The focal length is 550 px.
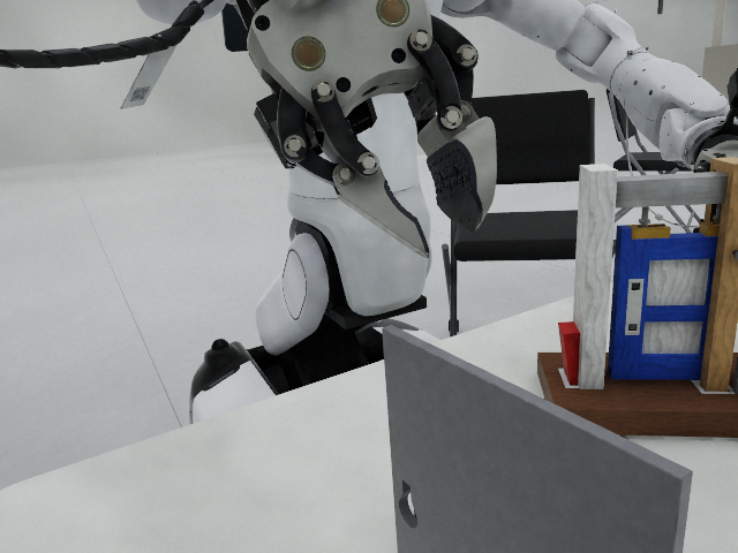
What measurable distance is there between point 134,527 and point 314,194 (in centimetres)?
55.1

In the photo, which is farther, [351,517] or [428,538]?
[351,517]

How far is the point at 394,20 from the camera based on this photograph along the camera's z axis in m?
0.22

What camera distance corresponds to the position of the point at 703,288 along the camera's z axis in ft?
1.52

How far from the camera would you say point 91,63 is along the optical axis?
19.2 centimetres

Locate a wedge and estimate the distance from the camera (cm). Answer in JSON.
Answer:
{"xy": [569, 341], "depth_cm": 48.5}

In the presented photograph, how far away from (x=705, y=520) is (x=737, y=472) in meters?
0.07

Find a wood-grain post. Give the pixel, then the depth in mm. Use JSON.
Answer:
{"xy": [594, 242], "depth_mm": 447}

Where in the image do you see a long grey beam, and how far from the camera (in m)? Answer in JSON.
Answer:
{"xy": [688, 189], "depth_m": 0.432}

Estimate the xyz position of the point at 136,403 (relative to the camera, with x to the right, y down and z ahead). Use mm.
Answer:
(-774, 424, 1816)

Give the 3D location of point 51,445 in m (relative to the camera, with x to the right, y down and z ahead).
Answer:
(-0.942, 0.501, 1.616)

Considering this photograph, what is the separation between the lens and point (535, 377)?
1.865 feet

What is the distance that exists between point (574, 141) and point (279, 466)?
1648 mm

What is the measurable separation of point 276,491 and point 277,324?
0.72 meters

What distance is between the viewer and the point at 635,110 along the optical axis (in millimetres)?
890

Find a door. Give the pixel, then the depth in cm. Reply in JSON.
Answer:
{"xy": [659, 252], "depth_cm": 45.5}

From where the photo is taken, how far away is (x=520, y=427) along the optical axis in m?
0.16

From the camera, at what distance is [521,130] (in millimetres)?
1826

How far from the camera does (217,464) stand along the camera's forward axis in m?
0.47

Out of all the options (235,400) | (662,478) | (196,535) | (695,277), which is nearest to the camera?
(662,478)

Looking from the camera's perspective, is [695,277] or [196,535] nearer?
[196,535]
